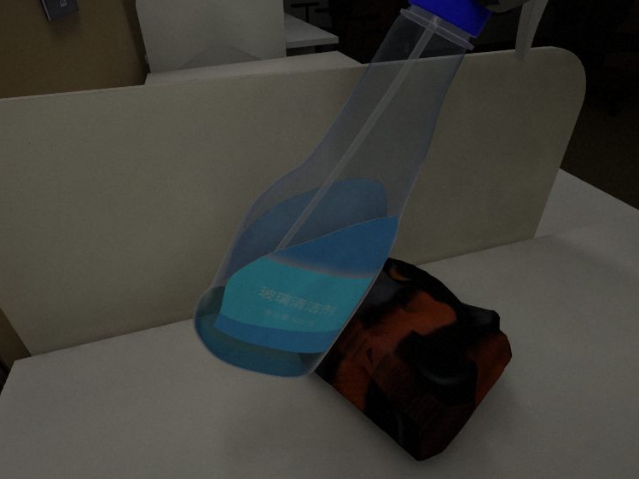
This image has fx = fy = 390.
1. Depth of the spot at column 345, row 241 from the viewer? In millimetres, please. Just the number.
189
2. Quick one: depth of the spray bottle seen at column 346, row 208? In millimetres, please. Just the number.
180
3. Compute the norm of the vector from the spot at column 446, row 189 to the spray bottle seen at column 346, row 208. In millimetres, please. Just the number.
242
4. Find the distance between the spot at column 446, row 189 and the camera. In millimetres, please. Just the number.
390
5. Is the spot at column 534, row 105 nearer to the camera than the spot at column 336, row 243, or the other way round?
spot at column 336, row 243
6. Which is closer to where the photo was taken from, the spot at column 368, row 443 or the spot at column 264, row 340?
spot at column 264, row 340
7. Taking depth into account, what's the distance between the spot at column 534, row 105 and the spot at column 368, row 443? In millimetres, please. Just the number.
326
